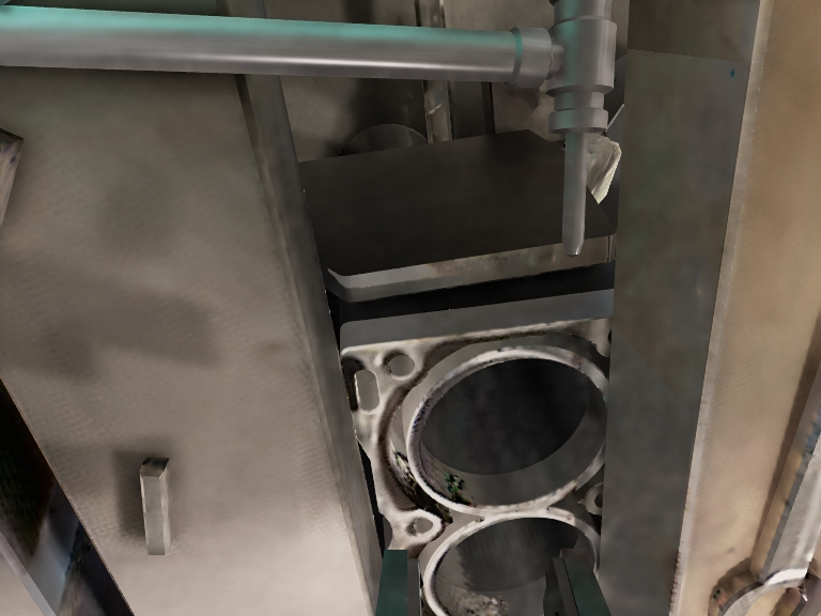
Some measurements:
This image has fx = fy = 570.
How far left or right of the fingertips is the spot at pixel (513, 211)?
Right: 3.8 cm
Ignoring left-right and up-down, how far ahead of the fingers along the tool axis is the spot at pixel (478, 347)?
About 12.4 cm
How far is the spot at pixel (439, 479) from the end of the gripper fingers?
About 15.3 cm
Would a 10 cm advance of the TCP along its approach vector fall short of the spot at pixel (513, 211)? True or false?
True
